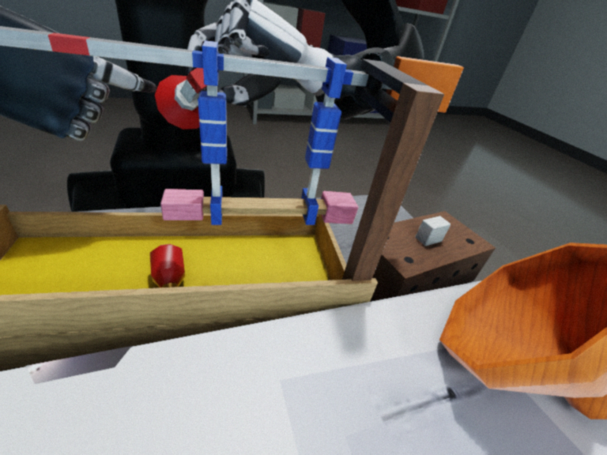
Taking depth into account, the bulb at pixel (164,268) and the pink block at pixel (346,206) are one hundred sixty-eight millimetres apart.
Taking depth into account, the wooden bar at pixel (184,199) and the spot at (98,349) are one hundred twenty-three millimetres apart.
Taking depth into account, the spot at (335,320) and the hanger at pixel (324,143) are one hundred thirty millimetres apart.
Taking depth into account, the spot at (196,234) and the spot at (155,313) are one hundred fifty-three millimetres apart.
Taking depth into account, the spot at (420,278) and the spot at (232,411) are one hundred ninety-five millimetres apart.
